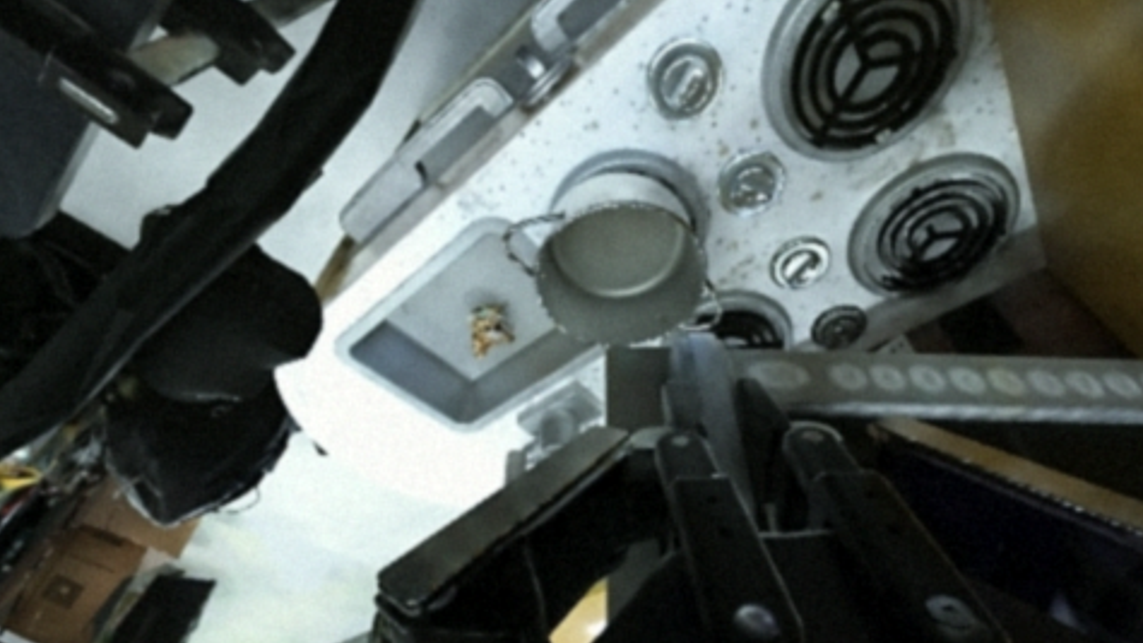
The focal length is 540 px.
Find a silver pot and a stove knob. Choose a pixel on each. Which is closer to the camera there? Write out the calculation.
Silver pot: at (641, 251), depth ≈ 45.3 cm
Stove knob: at (687, 68), depth ≈ 36.1 cm
Compare the depths: 36.1 < 45.3
Closer: stove knob
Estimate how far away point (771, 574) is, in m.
0.077
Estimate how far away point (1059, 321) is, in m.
0.462
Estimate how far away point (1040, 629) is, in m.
0.075
